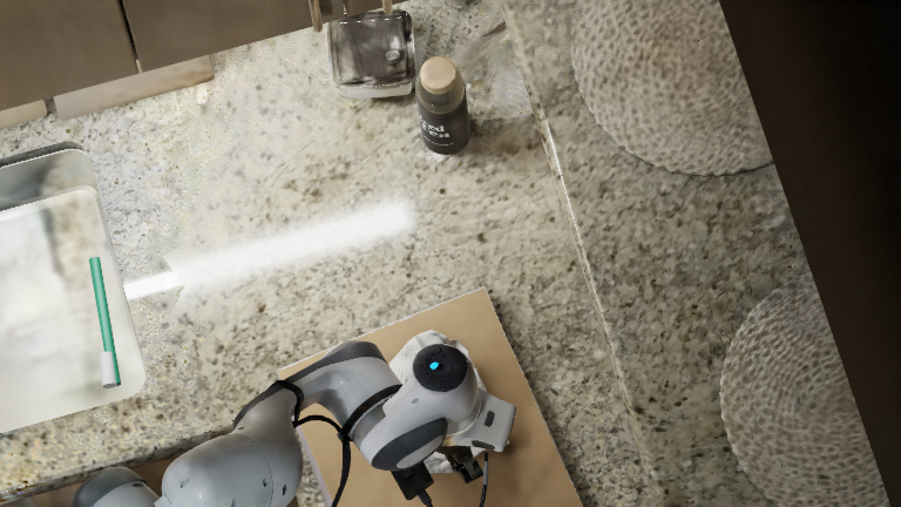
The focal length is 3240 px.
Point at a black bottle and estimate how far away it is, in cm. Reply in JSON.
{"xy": [444, 109], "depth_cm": 453.5}
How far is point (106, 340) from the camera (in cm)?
459.7
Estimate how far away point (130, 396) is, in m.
4.741
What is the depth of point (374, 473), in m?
4.496
